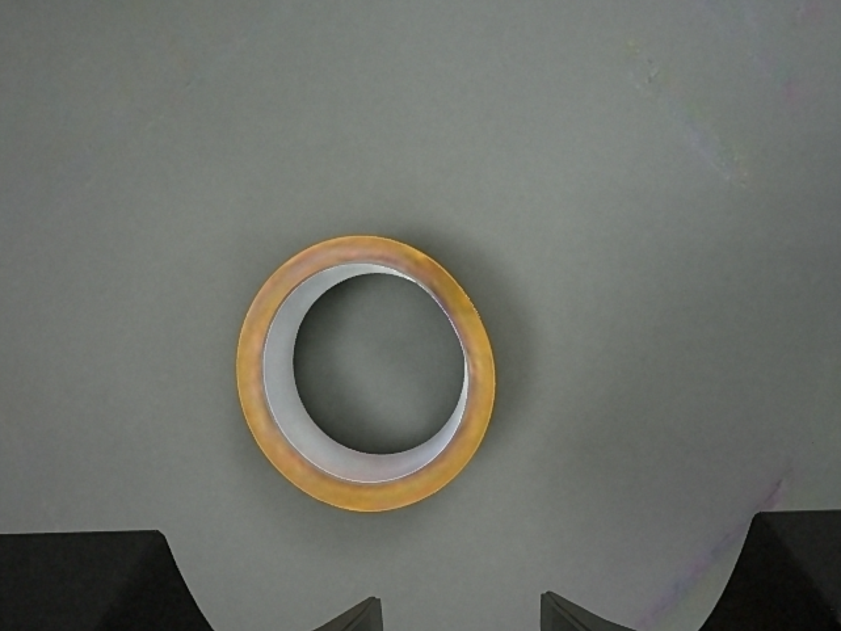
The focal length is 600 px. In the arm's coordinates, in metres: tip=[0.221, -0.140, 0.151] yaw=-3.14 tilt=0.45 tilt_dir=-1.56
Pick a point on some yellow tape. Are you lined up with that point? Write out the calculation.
Yellow tape: at (295, 458)
Going straight down, the gripper lands at: (458, 485)
Error right in the picture ~ -0.057 m
Error up in the picture ~ 0.022 m
Picture right, in the arm's axes = (cos(yaw), sin(yaw)) = (cos(-3.14), sin(-3.14)) = (-1.000, -0.002)
Picture up, in the arm's axes = (-sin(yaw), cos(yaw)) = (0.002, -1.000)
Move = error right * picture right + error up * picture up = -0.057 * (-1.000, -0.002) + 0.022 * (0.002, -1.000) = (0.057, -0.022) m
Goal = tip + move = (0.221, -0.140) + (0.057, -0.022) = (0.278, -0.162) m
Length of the move = sqrt(0.057**2 + (-0.022)**2) = 0.061 m
Lined up (within 0.02 m)? 0.061 >= 0.02, so no
